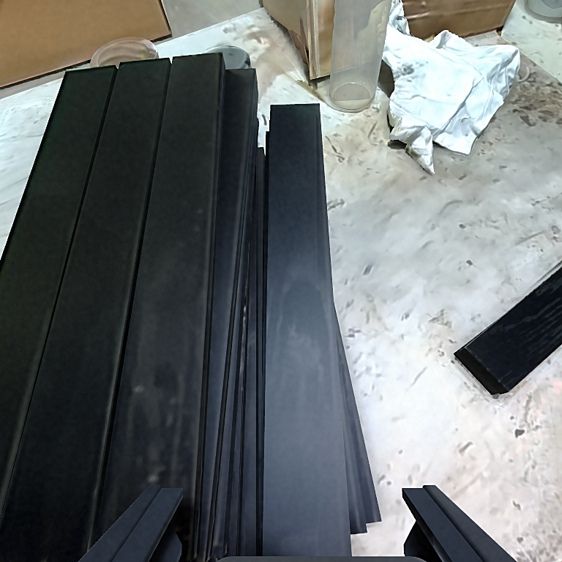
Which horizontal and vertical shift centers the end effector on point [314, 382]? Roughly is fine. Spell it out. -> right: two centimetres / up: three centimetres
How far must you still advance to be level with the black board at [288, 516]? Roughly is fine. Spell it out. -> seven centimetres
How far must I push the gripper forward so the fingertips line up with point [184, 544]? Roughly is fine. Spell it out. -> four centimetres
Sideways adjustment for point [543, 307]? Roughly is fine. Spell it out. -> right: twenty-four centimetres
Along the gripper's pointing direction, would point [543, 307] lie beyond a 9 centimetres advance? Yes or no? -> yes
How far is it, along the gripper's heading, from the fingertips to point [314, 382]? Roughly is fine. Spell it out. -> nine centimetres
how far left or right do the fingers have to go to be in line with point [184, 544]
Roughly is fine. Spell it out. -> left: five centimetres
